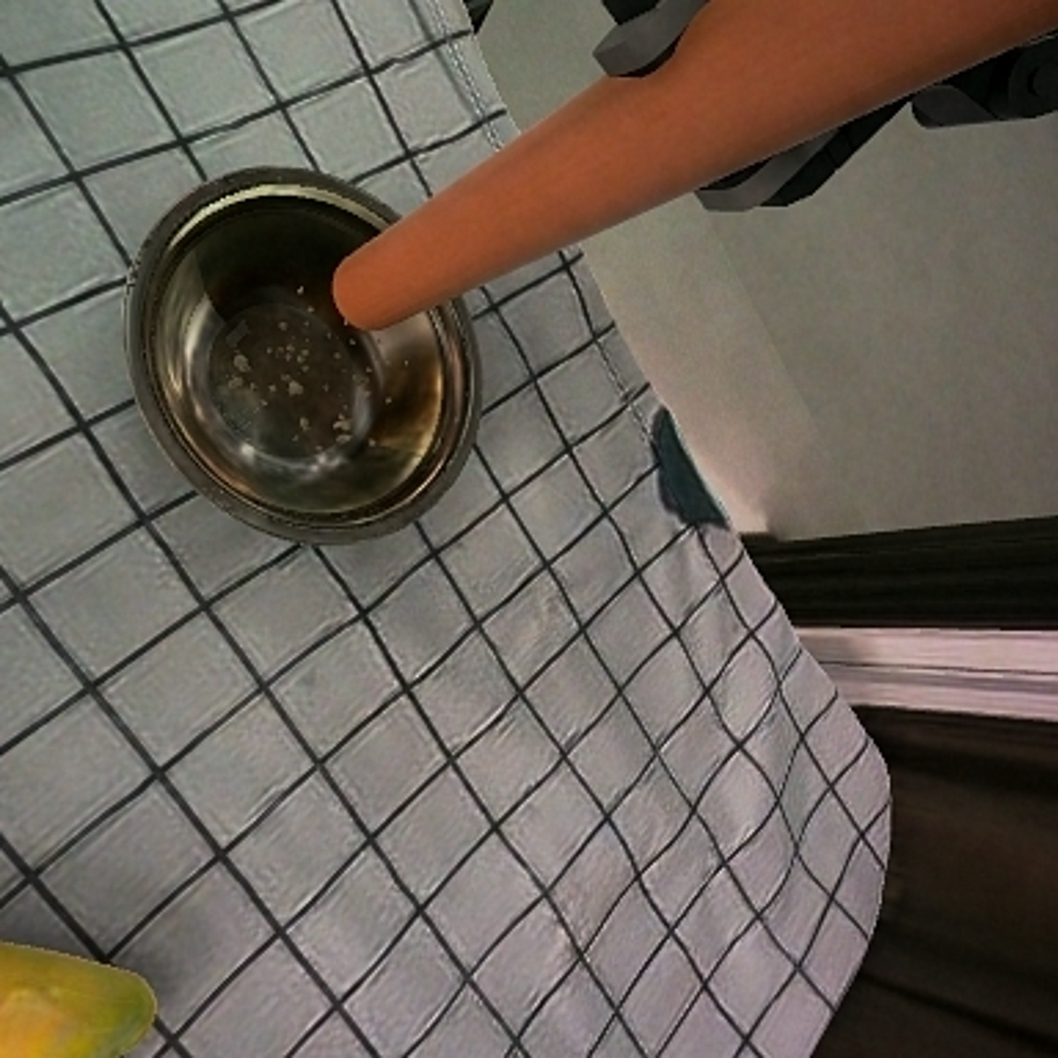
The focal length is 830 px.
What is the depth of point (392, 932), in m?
0.33
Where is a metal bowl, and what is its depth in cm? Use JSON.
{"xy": [406, 420], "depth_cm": 33.1}
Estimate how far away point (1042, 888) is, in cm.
43.0
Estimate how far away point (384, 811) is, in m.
0.33
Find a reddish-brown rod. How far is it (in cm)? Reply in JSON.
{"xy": [877, 56], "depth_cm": 10.8}
